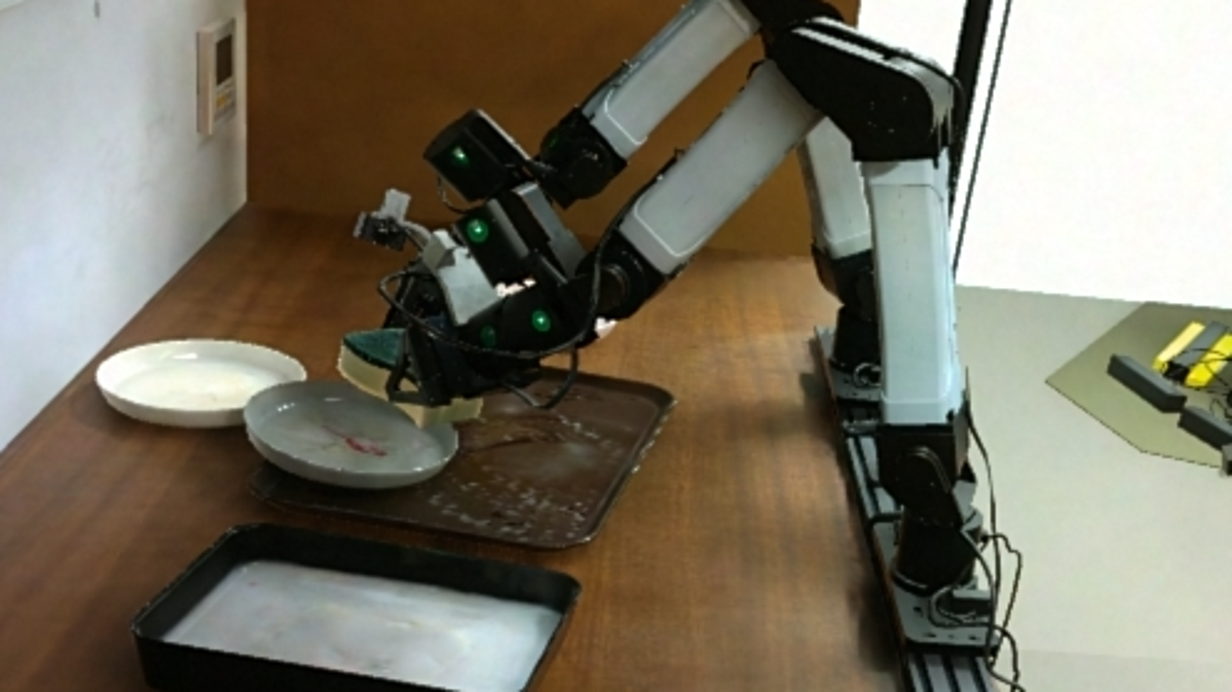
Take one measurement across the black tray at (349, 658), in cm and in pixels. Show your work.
True size ≈ 27.6 cm
Opposite edges: (156, 596), (551, 663)
Apparent size = √((551 - 156)² + (663 - 596)²) = 401 px
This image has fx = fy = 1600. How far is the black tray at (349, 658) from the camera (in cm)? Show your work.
Distance = focal length × true size / apparent size = 1600 × 27.6 / 401 = 110.1 cm
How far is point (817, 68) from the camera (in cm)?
109.0
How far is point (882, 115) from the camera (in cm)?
109.0
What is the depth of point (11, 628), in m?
1.10
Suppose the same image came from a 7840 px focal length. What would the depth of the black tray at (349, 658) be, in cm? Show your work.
Distance = focal length × true size / apparent size = 7840 × 27.6 / 401 = 539.6 cm
